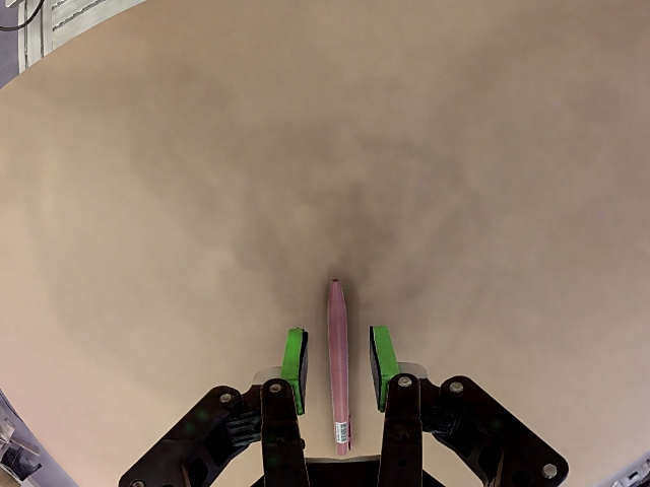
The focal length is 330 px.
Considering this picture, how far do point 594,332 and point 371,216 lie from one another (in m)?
0.199

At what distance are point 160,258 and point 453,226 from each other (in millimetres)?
157

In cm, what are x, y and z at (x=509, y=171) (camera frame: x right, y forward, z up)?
(9.5, 14.9, 3.7)

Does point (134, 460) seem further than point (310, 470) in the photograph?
Yes

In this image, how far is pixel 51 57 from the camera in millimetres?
126

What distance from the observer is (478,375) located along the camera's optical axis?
0.192 meters

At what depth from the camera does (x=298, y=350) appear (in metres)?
0.138

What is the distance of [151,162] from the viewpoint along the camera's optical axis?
149 mm

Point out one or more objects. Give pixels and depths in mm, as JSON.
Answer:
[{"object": "dusky pink pen", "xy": [336, 310], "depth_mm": 164}]

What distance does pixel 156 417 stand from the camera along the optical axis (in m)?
0.211

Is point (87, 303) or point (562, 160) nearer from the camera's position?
point (562, 160)

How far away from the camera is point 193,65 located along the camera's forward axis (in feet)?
0.440

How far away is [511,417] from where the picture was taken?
8.6cm

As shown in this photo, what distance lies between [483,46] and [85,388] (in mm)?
361

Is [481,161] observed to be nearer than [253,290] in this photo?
Yes

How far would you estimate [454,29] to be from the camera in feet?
0.417

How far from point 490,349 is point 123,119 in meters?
0.253

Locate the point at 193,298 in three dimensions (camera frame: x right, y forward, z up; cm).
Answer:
(-7.4, 17.4, -3.1)
